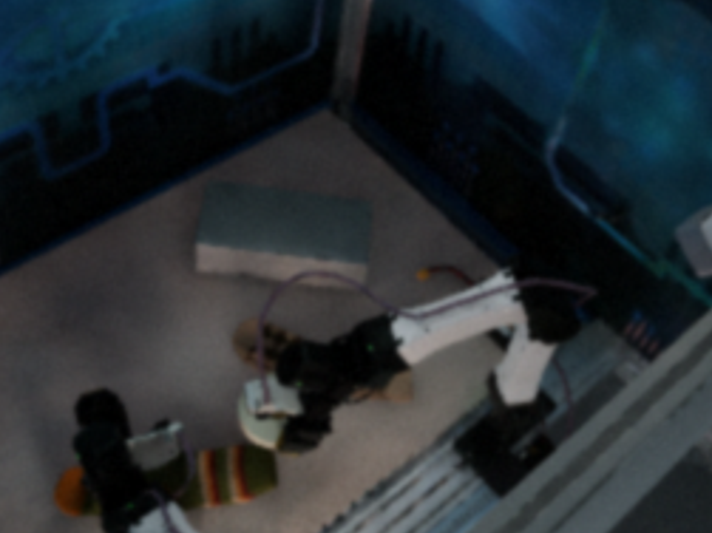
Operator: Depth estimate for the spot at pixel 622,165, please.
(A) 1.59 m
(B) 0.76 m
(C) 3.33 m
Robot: A
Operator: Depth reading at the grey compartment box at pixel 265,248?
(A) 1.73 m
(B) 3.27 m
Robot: A
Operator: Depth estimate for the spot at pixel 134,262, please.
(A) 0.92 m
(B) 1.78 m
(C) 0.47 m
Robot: B
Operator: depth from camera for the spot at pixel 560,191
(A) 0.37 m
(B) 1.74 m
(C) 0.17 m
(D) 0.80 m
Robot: B
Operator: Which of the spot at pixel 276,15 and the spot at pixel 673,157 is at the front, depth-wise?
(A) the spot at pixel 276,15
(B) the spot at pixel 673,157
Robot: B
